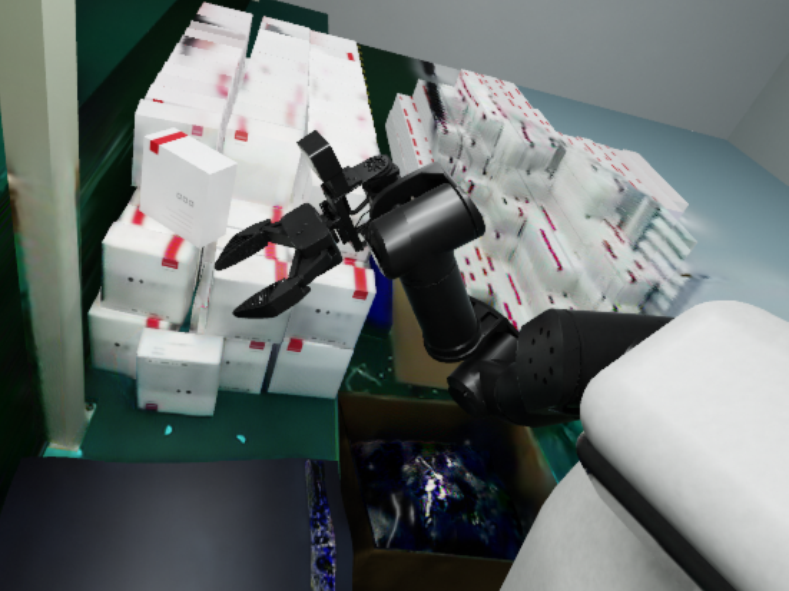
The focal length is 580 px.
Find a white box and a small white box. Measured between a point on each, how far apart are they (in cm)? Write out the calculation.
White box: pixel (142, 264), depth ≈ 87.3 cm
Small white box: pixel (176, 368), depth ≈ 89.7 cm
Difference in the image plane ≈ 16.8 cm
Depth difference = 89.7 − 87.3 = 2.4 cm
Total distance = √(difference in the image plane² + depth difference²) = √(16.8² + 2.4²) = 17.0 cm
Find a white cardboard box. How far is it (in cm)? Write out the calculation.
Location: (188, 209)
Opposite edges: (143, 163), (228, 211)
Span in the image = √((228 − 143)² + (211 − 163)²) = 98 px
True span ≈ 14.8 cm
Distance = focal length × true span ÷ span in the image = 580 × 14.8 ÷ 98 = 87.6 cm
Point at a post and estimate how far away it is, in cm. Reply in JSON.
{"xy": [47, 17], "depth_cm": 51.3}
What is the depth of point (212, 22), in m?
1.403
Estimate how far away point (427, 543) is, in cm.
128.7
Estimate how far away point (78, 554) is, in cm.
74.8
